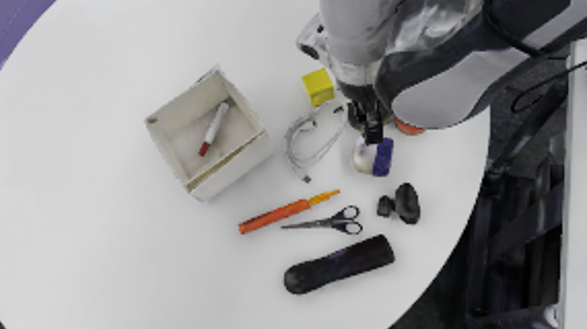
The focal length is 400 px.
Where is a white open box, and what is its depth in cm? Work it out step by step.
Pixel: (213, 173)
Edges: (167, 164), (250, 105)
Size in the image = √((250 - 167)² + (164 - 105)²) = 102 px
Actual size ≈ 19.7 cm
Depth = focal length × actual size / size in the image = 400 × 19.7 / 102 = 77.3 cm
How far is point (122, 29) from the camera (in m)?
1.051
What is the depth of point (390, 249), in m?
0.658
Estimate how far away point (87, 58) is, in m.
1.040
